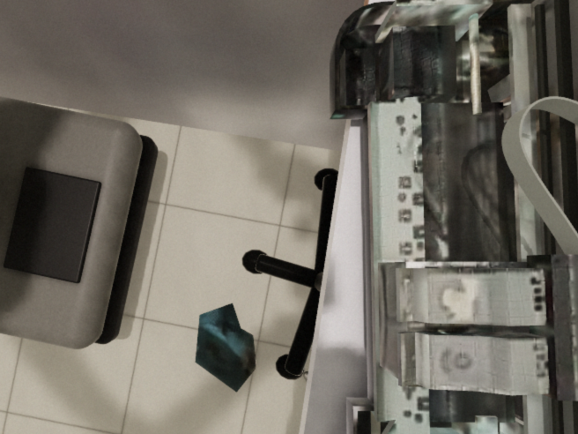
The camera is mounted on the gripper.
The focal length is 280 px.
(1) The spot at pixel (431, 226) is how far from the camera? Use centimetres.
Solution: 25.0
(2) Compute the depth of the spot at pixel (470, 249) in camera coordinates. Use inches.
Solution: 9.9
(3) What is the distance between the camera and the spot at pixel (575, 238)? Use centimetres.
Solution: 19.7
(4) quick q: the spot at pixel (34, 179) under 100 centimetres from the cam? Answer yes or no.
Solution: Yes.
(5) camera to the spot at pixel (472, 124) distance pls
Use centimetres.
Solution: 27.2
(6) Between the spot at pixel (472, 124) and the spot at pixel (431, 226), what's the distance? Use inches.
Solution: 3.5
